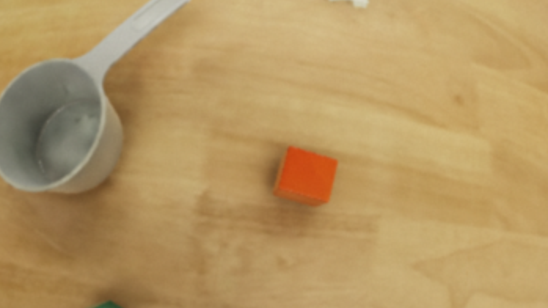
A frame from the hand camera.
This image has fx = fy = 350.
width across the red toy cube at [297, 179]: 3.5 centimeters.
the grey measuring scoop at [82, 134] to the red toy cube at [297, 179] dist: 16.1 centimeters.
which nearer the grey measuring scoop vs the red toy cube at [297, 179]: The red toy cube.
